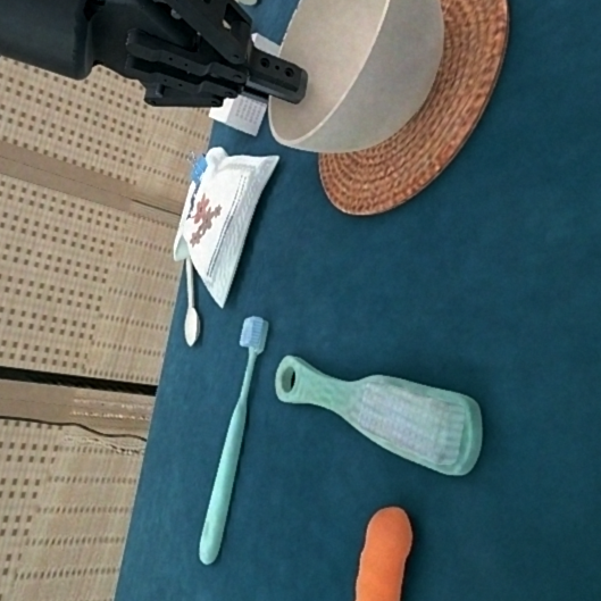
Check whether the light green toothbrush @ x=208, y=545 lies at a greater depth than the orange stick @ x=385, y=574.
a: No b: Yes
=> b: Yes
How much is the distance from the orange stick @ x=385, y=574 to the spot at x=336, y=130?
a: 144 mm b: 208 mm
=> b: 208 mm
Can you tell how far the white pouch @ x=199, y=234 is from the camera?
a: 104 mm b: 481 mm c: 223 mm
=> b: 481 mm
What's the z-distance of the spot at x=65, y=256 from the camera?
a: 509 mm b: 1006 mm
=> b: 1006 mm
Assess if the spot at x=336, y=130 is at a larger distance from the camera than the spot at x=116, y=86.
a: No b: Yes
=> a: No
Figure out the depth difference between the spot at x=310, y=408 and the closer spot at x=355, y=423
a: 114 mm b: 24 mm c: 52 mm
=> c: 52 mm
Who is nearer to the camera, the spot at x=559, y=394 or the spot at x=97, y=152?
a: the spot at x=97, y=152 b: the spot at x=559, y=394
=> b: the spot at x=559, y=394
